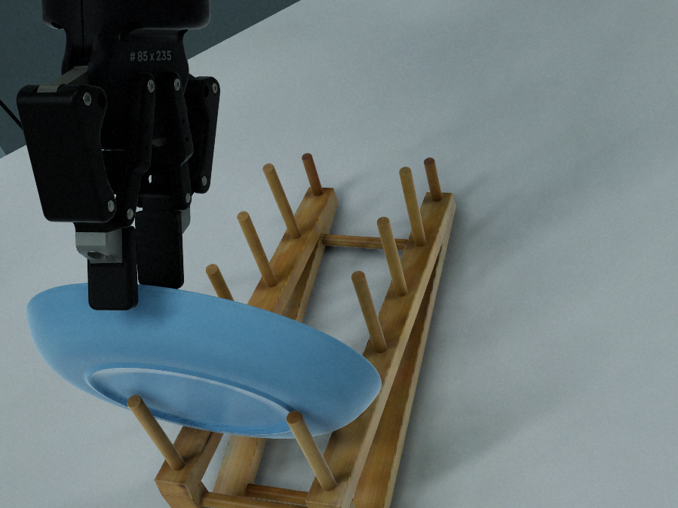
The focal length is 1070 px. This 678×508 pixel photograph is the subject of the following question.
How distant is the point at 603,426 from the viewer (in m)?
0.702

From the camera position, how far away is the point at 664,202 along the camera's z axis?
80.4cm

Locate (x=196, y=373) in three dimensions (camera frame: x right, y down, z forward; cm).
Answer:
(-7.0, 5.9, 52.5)

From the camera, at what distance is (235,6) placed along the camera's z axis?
2363mm

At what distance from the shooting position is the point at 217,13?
2363mm

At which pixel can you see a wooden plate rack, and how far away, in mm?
(361, 448), 632 mm

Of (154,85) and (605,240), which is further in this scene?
(605,240)

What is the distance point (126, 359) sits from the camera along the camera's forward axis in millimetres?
525

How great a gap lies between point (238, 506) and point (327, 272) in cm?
24.3

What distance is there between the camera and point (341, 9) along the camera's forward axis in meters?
1.037

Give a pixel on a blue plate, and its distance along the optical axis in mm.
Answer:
(203, 353), 505 mm

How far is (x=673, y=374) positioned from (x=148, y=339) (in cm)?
37.7

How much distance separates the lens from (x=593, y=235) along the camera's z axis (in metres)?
0.799

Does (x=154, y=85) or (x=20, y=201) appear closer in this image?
(x=154, y=85)

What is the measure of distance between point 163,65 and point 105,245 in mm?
92

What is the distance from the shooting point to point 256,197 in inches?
35.60

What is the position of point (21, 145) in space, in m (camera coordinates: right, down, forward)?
(-0.671, -0.230, 2.235)

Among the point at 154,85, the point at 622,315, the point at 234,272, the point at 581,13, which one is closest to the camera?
the point at 154,85

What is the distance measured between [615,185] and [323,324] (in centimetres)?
24.8
